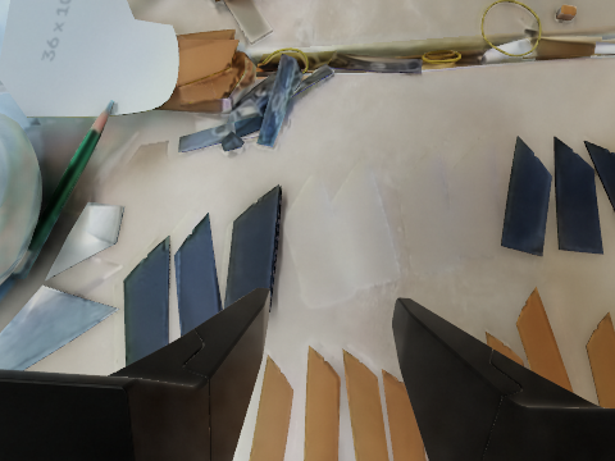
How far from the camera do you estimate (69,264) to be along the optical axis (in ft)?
0.641

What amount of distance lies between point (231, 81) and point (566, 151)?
0.198 meters

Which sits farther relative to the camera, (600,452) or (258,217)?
(258,217)

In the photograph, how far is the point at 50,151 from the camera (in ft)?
0.689

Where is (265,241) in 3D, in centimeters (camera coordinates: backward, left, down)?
(-18.6, 2.2, 0.6)

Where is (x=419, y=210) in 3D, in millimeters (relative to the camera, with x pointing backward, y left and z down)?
(-198, -64, -11)

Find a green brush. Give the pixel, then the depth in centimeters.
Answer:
(54, 201), 18.8 centimeters

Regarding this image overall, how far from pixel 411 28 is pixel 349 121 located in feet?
0.245

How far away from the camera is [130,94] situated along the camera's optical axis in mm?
188

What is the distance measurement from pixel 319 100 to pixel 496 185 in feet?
0.376

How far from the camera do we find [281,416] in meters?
0.178

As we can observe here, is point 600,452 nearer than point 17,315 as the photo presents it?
Yes

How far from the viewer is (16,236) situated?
16.4 cm

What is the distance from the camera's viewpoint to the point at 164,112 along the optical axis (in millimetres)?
213

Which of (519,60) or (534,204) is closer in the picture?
(534,204)

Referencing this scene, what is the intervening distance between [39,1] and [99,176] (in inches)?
3.54

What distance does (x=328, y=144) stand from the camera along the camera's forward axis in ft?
0.678

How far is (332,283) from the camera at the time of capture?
0.192m
